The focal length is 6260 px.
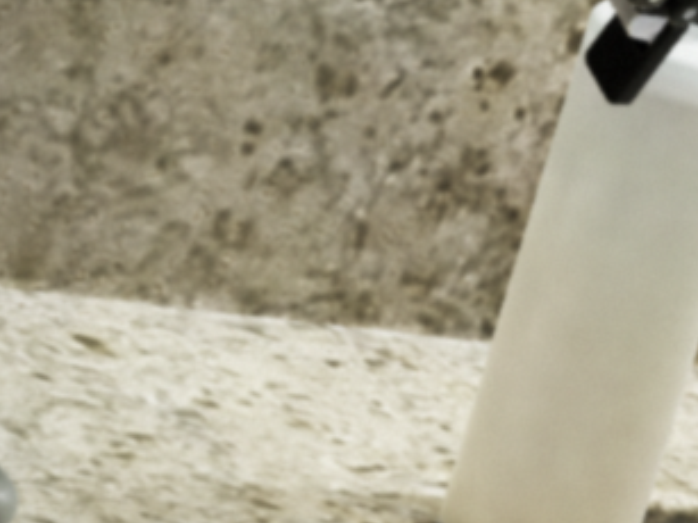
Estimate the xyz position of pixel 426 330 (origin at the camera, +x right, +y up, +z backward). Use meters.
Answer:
(0.026, -0.024, -2.135)

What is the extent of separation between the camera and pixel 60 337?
203.4 cm

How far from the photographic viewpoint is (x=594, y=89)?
1911 mm

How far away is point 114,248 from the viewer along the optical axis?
6.805 feet

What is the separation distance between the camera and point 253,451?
1986 millimetres

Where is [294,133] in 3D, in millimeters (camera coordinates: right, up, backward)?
(-18, 43, -2083)

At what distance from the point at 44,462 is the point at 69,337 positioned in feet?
0.38

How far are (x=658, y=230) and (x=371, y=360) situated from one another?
0.21m

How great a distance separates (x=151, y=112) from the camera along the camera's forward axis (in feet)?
6.75

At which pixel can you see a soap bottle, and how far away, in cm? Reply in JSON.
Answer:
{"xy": [596, 253], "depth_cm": 191.6}

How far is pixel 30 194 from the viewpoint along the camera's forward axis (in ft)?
6.74

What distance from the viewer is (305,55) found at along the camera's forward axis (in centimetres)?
207.2

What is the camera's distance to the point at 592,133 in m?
1.91
